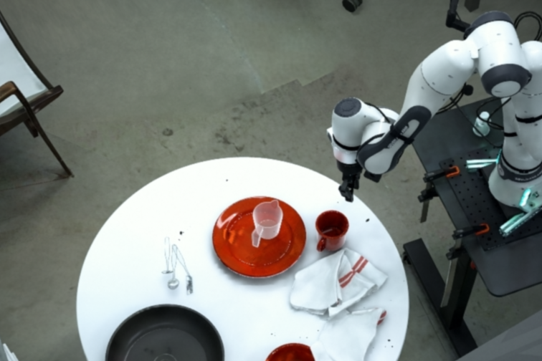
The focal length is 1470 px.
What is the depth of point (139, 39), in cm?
540.5
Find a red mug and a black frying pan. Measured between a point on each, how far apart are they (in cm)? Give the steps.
Red mug: at (333, 225), depth ≈ 412.4 cm
Black frying pan: at (178, 353), depth ≈ 393.9 cm
Gap in the image plane ≈ 54.6 cm
Depth gap = 412.4 - 393.9 = 18.5 cm
Distance = √(gap in the image plane² + depth gap²) = √(54.6² + 18.5²) = 57.6 cm
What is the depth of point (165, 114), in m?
5.231
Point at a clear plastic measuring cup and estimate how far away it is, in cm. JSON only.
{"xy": [267, 230], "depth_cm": 404.0}
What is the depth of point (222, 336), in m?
3.967
